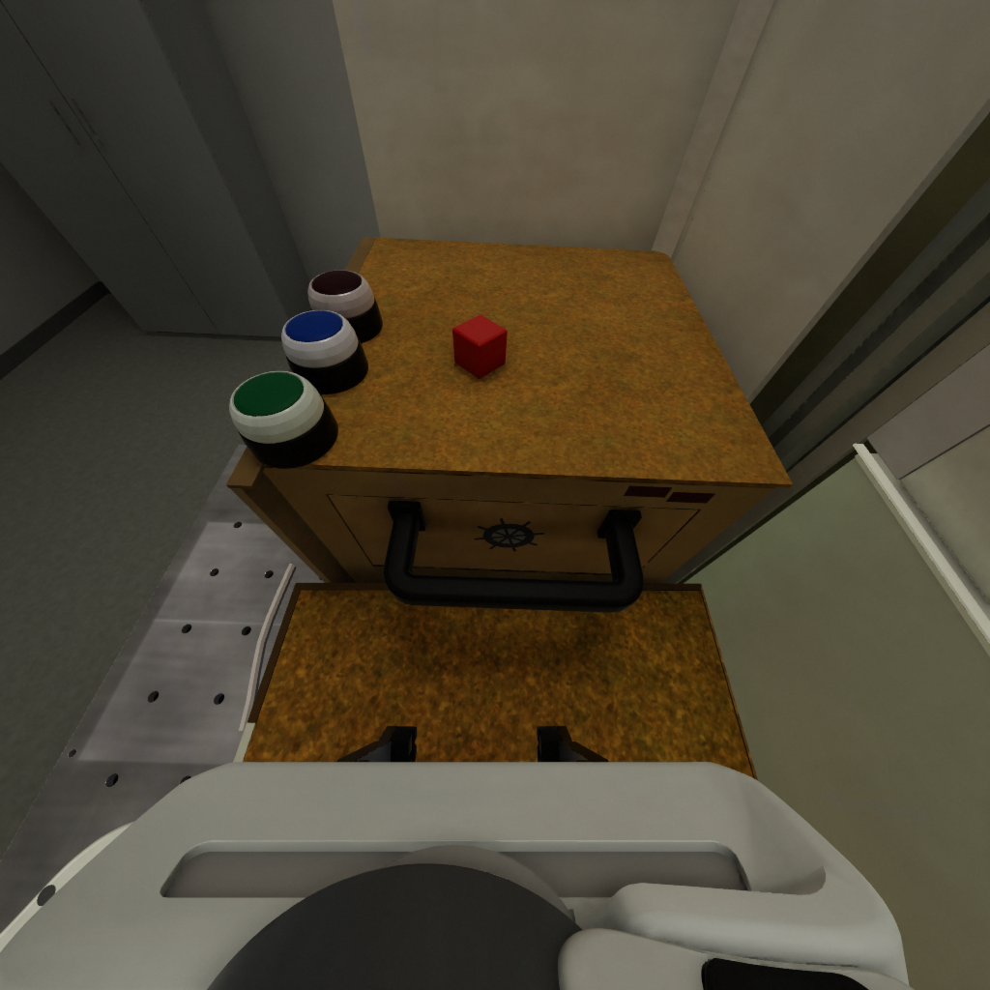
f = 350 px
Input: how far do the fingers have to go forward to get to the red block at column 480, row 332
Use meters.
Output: Approximately 0.09 meters.
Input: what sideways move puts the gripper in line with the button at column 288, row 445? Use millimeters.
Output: Left by 136 millimeters.
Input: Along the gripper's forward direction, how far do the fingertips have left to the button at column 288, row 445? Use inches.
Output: Approximately 2 inches.
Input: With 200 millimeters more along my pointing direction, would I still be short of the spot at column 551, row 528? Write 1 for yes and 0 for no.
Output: 0
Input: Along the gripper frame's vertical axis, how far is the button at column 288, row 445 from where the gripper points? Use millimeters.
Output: Up by 168 millimeters.
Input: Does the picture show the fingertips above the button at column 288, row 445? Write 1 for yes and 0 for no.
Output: 0.
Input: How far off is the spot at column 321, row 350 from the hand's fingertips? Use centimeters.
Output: Approximately 29 centimeters.
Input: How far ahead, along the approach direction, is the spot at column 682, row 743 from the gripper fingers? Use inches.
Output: Approximately 7 inches.
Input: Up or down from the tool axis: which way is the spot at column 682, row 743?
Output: Down.
